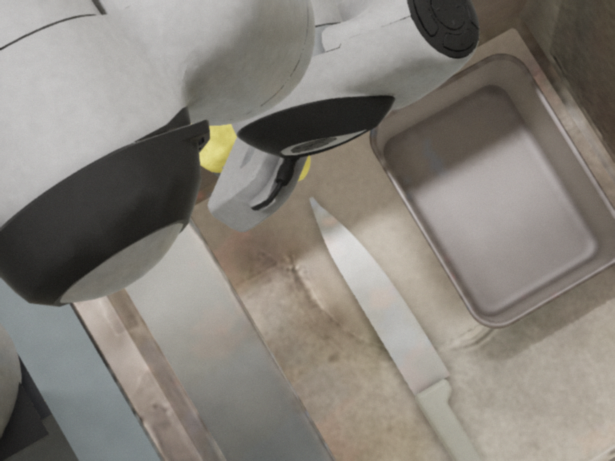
[request] Between the spot at (54, 291) and the gray tray at (485, 227), what's the distance?
[reply] Around 1.05 m, point to point.
[request] Who is nearer to the camera, the knife at (418, 350) or the spot at (54, 291)?
[reply] The spot at (54, 291) is the nearer one.
[request] Measure how far the spot at (524, 411) and the knife at (418, 350) are from each other.
[reply] Somewhere around 0.12 m.
[request] How far is the spot at (524, 411) from where the picture was taken?
[reply] I'd say 1.77 m.
[request] In this picture, how far from the camera is the spot at (222, 138)?
[reply] Somewhere near 1.39 m.
[request] Please report the distance between the lens and the gray tray at (485, 227).
[reply] Somewhere near 1.80 m.
[request] Which has the larger distance to the camera, the spot at (275, 282) or the spot at (2, 356)?
[reply] The farther one is the spot at (275, 282).
